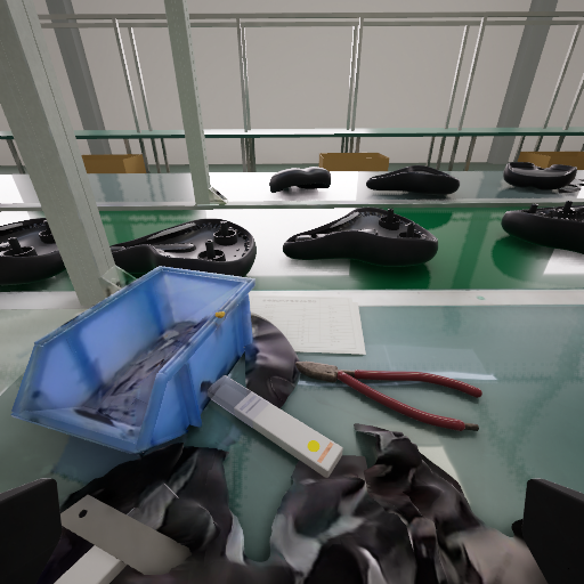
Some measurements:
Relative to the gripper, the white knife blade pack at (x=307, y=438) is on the right.
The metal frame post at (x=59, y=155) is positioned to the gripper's left.
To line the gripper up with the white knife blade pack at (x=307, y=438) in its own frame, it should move 0.011 m right and 0.085 m down.
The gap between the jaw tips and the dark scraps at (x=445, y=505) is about 0.177 m.
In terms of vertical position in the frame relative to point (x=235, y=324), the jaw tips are further down.
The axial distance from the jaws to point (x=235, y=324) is 0.239 m.
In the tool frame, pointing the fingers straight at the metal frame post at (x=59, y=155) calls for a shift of 0.242 m left and 0.151 m up.
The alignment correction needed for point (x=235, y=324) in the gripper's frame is 0.055 m left and 0.018 m down.
